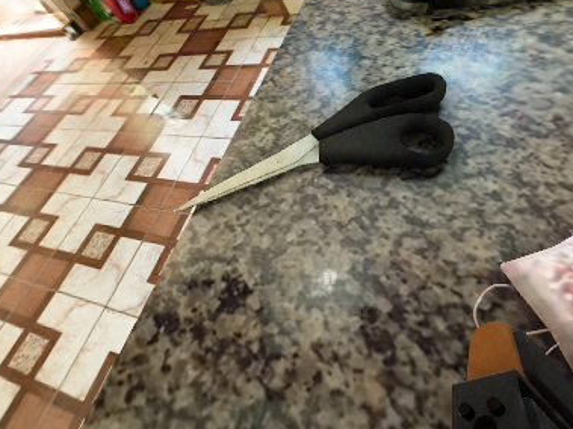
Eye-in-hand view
### Where along the depth axis is the black-handled scissors at (371, 138), counting from the camera?
[A] 30.2 centimeters [B] 56.5 centimeters [C] 16.2 centimeters
C

### In this picture, how far from the camera is the surface at (416, 192)?
[A] 14.7 centimeters [B] 35.4 centimeters [C] 22.8 centimeters
A

### Estimate, in the real 3D scene, the distance from the black-handled scissors at (371, 138) to the surface at (543, 77).
[A] 28.1 centimeters [B] 58.9 centimeters [C] 13.4 centimeters [D] 6.4 centimeters
C

### As seen in the photo, which lies farther from the camera: the surface at (416, 411) or the surface at (543, 77)?
[A] the surface at (416, 411) [B] the surface at (543, 77)
B

